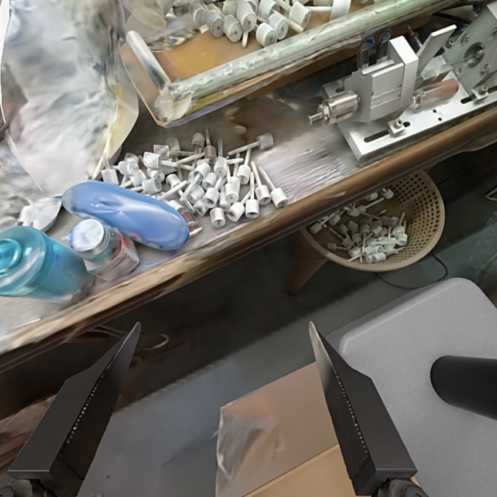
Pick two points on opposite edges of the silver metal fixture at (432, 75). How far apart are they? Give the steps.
Physical size ≈ 13.8 cm
Endpoints: (415, 32), (452, 122)
Size in the image = √((452 − 415)² + (122 − 32)²) = 97 px
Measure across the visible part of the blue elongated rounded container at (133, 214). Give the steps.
Physical size ≈ 17.2 cm
Endpoints: (69, 188), (188, 237)
Size in the image = √((188 − 69)² + (237 − 188)²) = 129 px
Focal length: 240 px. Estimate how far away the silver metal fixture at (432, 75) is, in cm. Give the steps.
Depth = focal length × physical size ÷ size in the image = 240 × 13.8 ÷ 97 = 34.1 cm
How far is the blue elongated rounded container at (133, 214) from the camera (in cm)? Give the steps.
Depth = focal length × physical size ÷ size in the image = 240 × 17.2 ÷ 129 = 32.0 cm
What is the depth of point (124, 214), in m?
0.312
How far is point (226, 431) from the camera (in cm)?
51.1
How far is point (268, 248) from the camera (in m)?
1.074
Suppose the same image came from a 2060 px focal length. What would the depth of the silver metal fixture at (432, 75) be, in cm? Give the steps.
Depth = focal length × physical size ÷ size in the image = 2060 × 13.8 ÷ 97 = 293.1 cm
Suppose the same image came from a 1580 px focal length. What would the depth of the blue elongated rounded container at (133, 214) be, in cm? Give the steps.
Depth = focal length × physical size ÷ size in the image = 1580 × 17.2 ÷ 129 = 210.7 cm
